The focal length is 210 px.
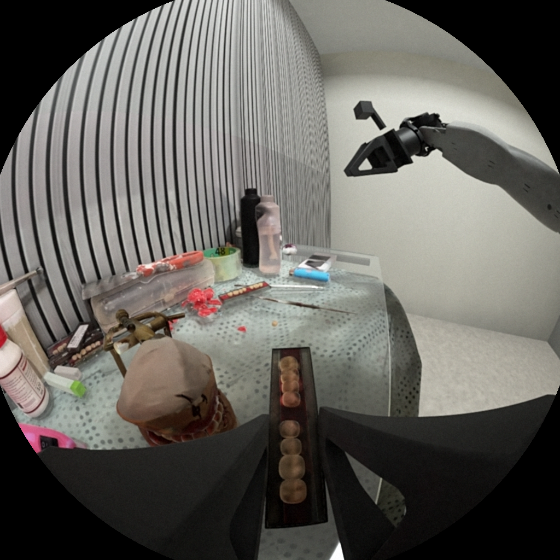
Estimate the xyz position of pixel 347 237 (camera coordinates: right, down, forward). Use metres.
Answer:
(0.616, -0.387, 1.787)

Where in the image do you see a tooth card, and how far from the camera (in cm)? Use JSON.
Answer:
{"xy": [290, 445], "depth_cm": 5.8}

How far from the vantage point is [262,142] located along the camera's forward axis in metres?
0.578

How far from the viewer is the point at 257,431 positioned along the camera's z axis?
41 millimetres

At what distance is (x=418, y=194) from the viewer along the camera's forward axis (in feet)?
4.425

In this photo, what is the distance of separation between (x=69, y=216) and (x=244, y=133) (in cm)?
49.7

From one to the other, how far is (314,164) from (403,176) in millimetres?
840

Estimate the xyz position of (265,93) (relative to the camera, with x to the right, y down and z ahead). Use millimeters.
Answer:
(-52, -671, 527)

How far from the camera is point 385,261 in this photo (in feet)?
5.539

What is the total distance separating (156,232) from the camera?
0.308 metres

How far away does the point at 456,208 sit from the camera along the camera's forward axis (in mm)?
1205

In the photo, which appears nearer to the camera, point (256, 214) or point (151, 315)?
point (151, 315)

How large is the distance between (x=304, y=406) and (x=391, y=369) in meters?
0.227

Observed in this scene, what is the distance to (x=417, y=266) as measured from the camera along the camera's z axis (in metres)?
1.549

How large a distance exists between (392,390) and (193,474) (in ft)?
0.914

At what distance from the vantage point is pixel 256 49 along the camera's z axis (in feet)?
1.322

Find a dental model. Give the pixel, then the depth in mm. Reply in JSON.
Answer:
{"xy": [163, 404], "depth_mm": 71}

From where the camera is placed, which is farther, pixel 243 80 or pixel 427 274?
pixel 427 274

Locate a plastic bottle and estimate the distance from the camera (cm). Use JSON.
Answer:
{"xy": [266, 212], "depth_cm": 36.0}

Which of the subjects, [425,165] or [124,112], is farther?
[425,165]
